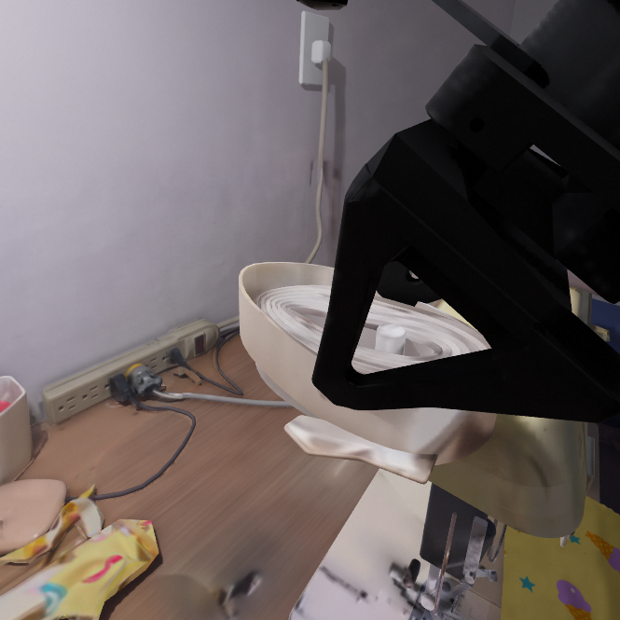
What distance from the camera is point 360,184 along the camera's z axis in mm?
85

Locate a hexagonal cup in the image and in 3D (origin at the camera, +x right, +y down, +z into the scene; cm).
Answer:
(5, 445), at (-31.0, 13.4, 46.3)

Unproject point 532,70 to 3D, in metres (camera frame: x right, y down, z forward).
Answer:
(0.048, -0.051, 0.088)

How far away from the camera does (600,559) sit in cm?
38.0

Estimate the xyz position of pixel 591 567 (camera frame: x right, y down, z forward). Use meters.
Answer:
(0.213, 0.190, 0.372)

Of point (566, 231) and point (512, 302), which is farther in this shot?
point (566, 231)

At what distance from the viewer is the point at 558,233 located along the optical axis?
123 mm

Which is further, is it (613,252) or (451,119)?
(613,252)

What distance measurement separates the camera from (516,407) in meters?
0.10

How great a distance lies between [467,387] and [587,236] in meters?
0.05

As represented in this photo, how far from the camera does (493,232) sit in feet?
0.26

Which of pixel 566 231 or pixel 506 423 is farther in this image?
pixel 506 423

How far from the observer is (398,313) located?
7.07 inches

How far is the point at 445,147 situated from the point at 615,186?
0.03 metres

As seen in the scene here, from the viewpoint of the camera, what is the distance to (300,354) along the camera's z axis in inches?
5.80

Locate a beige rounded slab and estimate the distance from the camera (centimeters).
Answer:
(6, 505), 45.5 centimeters

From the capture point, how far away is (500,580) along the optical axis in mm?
367

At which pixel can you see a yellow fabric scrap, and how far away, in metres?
(112,562), 0.385 metres

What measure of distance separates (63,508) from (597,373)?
1.647 ft

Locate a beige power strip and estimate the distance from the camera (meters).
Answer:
(65, 405), 0.567 meters

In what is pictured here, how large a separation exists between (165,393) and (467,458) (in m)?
0.48
